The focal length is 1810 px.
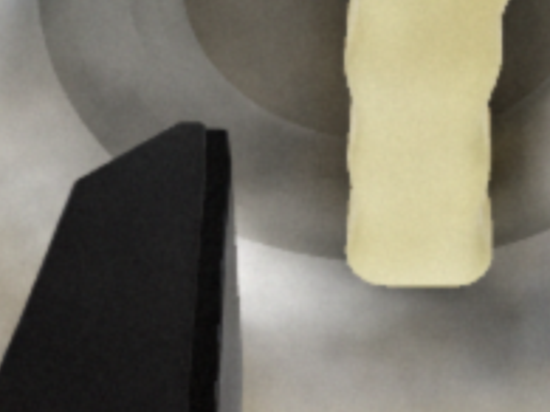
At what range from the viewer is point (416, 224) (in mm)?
161

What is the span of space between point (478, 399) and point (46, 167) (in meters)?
0.048

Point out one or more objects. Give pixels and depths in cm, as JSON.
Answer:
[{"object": "yellow wavy stick", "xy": [427, 46], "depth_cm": 14.7}]

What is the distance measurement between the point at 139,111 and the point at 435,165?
0.098 ft

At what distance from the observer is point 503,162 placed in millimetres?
173

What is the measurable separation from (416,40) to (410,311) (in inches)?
1.59

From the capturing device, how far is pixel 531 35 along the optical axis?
16.4 cm

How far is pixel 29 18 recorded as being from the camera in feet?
0.519

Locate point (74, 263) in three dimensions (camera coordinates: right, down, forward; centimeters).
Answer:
(-1.2, 0.4, 11.2)

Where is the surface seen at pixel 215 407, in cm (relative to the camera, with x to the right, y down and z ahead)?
(-0.3, 1.1, 10.3)

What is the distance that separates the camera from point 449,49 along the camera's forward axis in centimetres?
14.7

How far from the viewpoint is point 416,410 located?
178 mm

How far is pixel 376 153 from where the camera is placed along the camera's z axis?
156 mm

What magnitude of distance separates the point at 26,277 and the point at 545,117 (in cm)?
5.1

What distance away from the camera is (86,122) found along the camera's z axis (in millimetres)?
167
